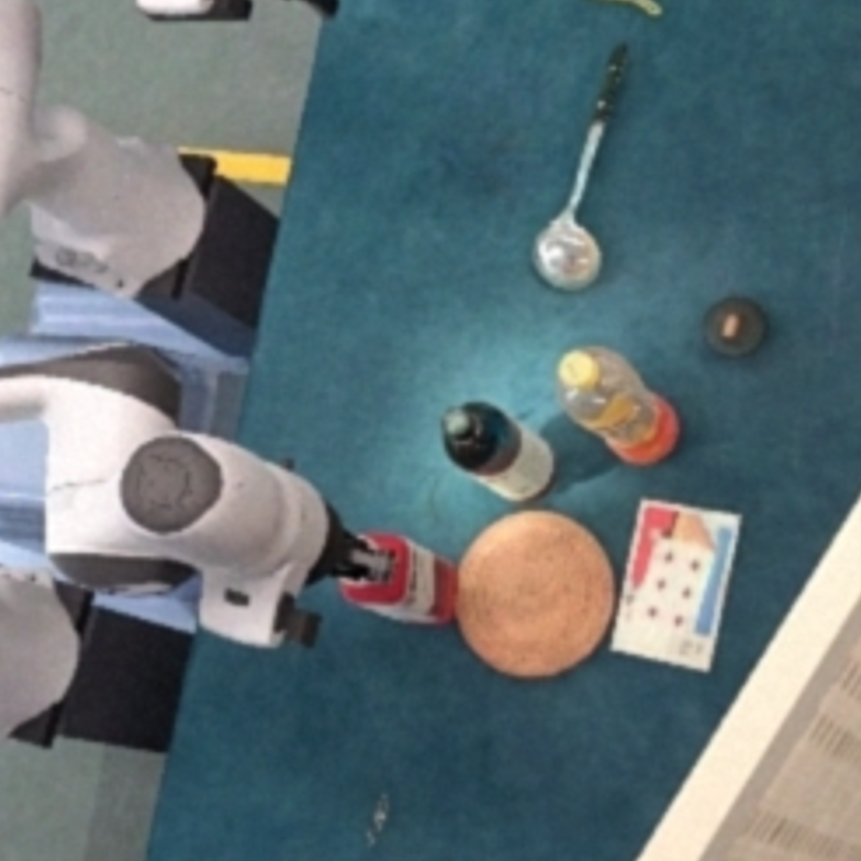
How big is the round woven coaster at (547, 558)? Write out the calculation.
Physical size ≈ 15.8 cm
Edges: (476, 653), (594, 535)
Size in the image = √((594 − 476)² + (653 − 535)²) = 167 px
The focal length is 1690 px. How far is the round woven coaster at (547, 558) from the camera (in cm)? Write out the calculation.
Depth = focal length × physical size / size in the image = 1690 × 15.8 / 167 = 159.9 cm
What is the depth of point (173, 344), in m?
2.317
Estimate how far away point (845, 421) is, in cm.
151.9
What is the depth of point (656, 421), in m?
1.530
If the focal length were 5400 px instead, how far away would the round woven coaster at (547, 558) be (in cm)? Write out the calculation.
Depth = focal length × physical size / size in the image = 5400 × 15.8 / 167 = 510.9 cm
